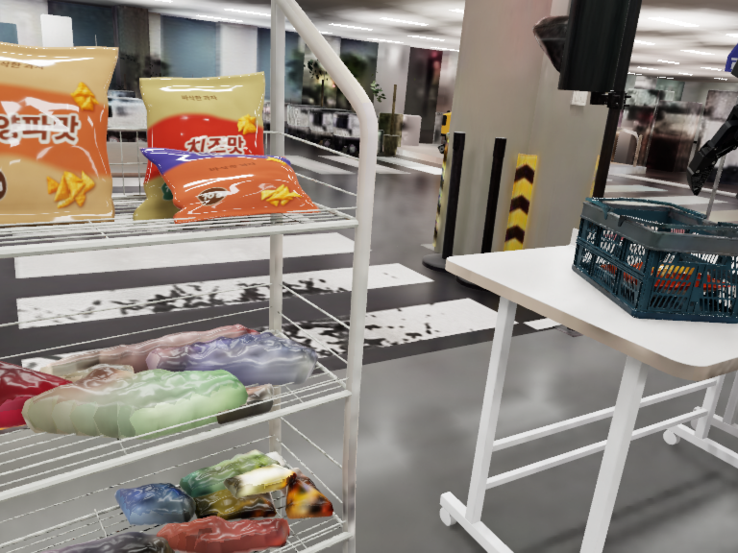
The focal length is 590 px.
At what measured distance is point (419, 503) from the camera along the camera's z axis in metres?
1.662

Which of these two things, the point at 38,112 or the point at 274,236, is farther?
the point at 274,236

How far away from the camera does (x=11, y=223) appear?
68.0 centimetres

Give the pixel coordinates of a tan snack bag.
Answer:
[21, 174]

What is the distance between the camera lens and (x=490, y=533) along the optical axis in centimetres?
146.3

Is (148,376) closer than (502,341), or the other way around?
(148,376)

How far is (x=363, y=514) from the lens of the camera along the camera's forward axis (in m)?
1.600

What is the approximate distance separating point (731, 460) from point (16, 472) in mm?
2163

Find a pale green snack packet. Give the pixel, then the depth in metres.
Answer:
(141,410), 0.719 metres

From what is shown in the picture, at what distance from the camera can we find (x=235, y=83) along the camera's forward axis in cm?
87.6

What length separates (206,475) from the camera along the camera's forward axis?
3.271 feet

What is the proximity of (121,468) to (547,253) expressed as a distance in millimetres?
1330

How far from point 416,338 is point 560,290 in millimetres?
1650

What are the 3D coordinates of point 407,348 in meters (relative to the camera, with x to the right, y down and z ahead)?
(0.176, 0.329, 2.669)

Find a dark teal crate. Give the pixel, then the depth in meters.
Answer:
[612,221], 1.143 meters

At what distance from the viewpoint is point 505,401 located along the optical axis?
2.275 metres

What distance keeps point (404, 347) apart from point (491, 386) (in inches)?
51.89

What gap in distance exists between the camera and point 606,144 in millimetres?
2756

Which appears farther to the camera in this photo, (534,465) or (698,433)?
(698,433)

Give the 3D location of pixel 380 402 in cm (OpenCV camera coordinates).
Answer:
(4.1, 47.0, 218.5)

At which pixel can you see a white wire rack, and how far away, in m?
(350, 448), 0.903 m
